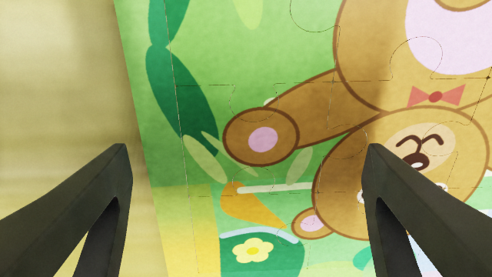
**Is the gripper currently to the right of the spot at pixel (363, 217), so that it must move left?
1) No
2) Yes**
1) No

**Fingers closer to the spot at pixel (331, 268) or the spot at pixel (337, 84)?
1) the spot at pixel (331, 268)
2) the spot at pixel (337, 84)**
2) the spot at pixel (337, 84)

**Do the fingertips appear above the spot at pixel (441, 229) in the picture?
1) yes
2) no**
1) yes

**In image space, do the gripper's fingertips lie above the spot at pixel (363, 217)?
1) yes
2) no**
1) yes

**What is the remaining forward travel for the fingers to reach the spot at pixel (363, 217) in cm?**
0.8 centimeters.

